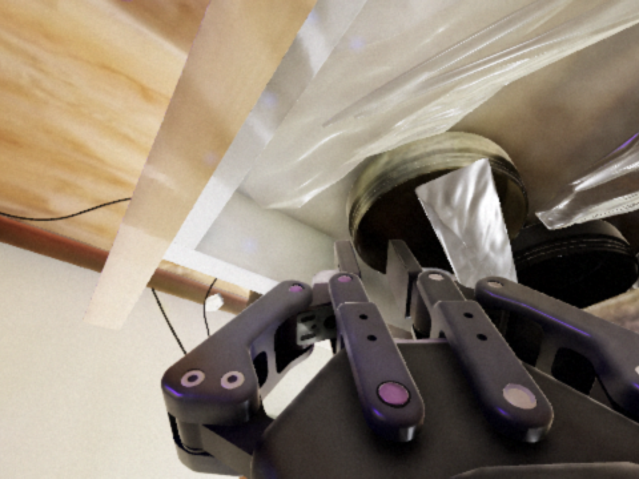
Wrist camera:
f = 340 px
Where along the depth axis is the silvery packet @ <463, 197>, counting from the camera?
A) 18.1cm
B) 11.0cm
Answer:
A
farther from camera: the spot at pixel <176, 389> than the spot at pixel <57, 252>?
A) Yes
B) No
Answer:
B
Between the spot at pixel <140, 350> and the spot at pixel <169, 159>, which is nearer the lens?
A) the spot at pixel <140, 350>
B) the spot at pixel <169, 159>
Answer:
B
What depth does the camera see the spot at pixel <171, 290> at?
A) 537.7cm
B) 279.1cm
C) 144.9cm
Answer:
C
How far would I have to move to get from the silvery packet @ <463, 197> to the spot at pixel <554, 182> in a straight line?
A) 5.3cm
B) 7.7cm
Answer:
B
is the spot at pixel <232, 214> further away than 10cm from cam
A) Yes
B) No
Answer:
A
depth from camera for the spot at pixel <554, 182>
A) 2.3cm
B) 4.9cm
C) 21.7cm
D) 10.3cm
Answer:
C
